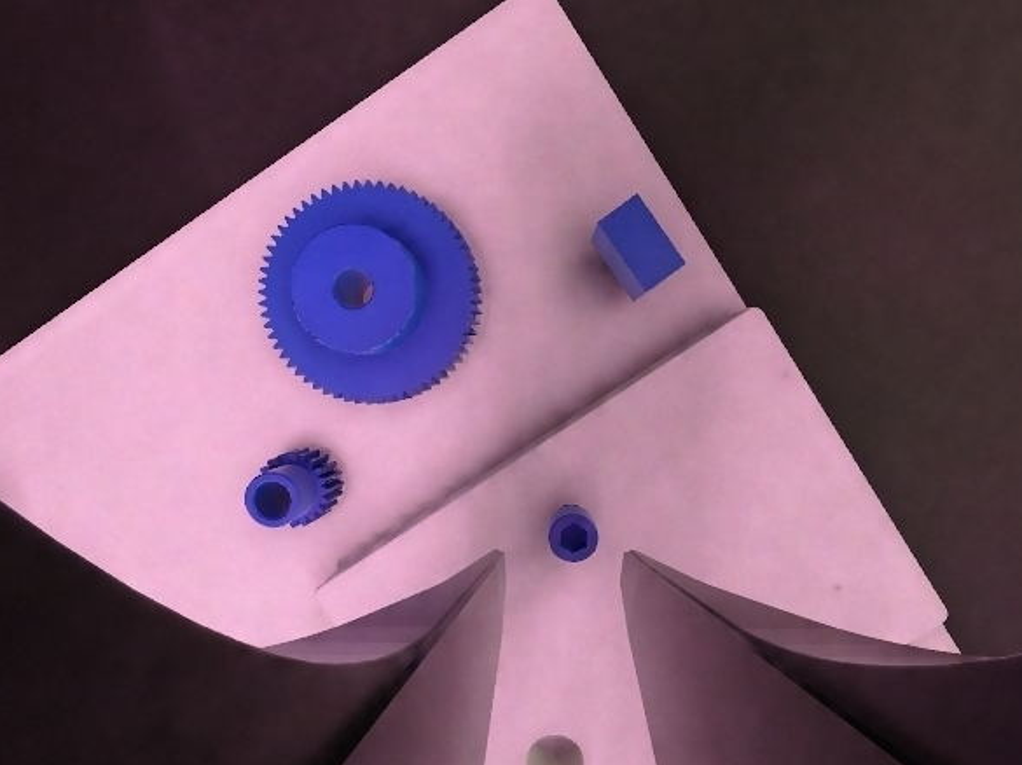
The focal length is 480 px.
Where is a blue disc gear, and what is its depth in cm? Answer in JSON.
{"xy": [427, 337], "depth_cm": 13.7}
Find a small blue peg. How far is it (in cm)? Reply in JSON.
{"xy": [579, 528], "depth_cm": 12.7}
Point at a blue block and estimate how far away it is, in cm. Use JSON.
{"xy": [649, 248], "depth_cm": 11.9}
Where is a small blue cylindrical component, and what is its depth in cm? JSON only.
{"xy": [303, 500], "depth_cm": 13.2}
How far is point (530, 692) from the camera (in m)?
0.141
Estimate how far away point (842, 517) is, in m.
0.136
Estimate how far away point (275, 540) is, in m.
0.152
